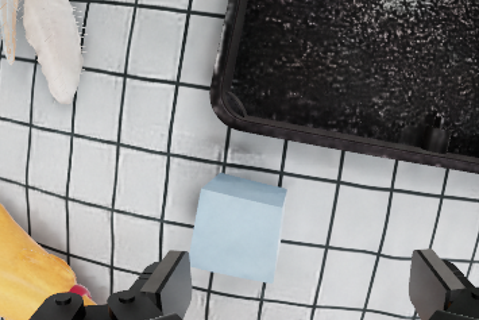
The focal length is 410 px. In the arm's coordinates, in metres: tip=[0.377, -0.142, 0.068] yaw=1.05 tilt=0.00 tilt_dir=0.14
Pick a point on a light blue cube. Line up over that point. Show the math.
Light blue cube: at (246, 205)
Going straight down, the gripper lands at: (296, 193)
Error right in the image ≈ -0.029 m
Error up in the image ≈ 0.006 m (measured in the arm's xy plane; from this camera angle, the point appears below the landing spot)
Image right, in the arm's axes = (cos(yaw), sin(yaw)) = (cos(1.05), sin(1.05)) = (0.498, 0.867)
Image up, in the arm's axes = (-sin(yaw), cos(yaw)) = (-0.867, 0.498)
Move = error right × image right + error up × image up = -0.029 × (0.498, 0.867) + 0.006 × (-0.867, 0.498) = (-0.020, -0.022) m
Target = tip + move = (0.377, -0.142) + (-0.020, -0.022) = (0.357, -0.164) m
Distance to move = √((-0.020)² + (-0.022)²) = 0.030 m
Lined up to begin with (within 0.02 m)? 0.030 ≥ 0.02, so no
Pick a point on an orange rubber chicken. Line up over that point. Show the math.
Orange rubber chicken: at (22, 270)
Going straight down, the gripper lands at: (296, 193)
Error right in the image ≈ -0.190 m
Error up in the image ≈ -0.053 m
Image right, in the arm's axes = (cos(yaw), sin(yaw)) = (cos(1.05), sin(1.05)) = (0.498, 0.867)
Image up, in the arm's axes = (-sin(yaw), cos(yaw)) = (-0.867, 0.498)
Move = error right × image right + error up × image up = -0.190 × (0.498, 0.867) + (-0.053) × (-0.867, 0.498) = (-0.049, -0.191) m
Target = tip + move = (0.377, -0.142) + (-0.049, -0.191) = (0.328, -0.333) m
Distance to move = √((-0.049)² + (-0.191)²) = 0.197 m
Lined up to begin with (within 0.02 m)? 0.197 ≥ 0.02, so no
